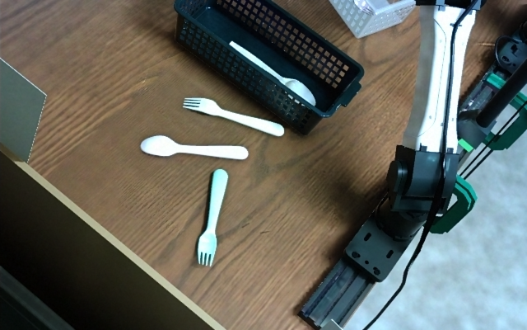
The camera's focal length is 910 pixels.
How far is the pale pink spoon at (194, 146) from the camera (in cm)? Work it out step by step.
Physical size: about 15.8 cm
Edges: (140, 144), (246, 149)
Apparent size = sqrt((246 - 140)^2 + (149 - 144)^2) = 106 px
Depth = focal length * physical size / apparent size = 910 * 15.8 / 106 = 135.6 cm
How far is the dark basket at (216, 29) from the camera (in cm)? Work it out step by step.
Physical size: about 14.0 cm
Edges: (237, 86), (290, 14)
Apparent size = sqrt((290 - 237)^2 + (86 - 14)^2) = 89 px
Depth = focal length * physical size / apparent size = 910 * 14.0 / 89 = 143.1 cm
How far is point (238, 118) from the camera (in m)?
1.395
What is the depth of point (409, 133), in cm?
125.2
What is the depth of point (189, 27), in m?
1.385
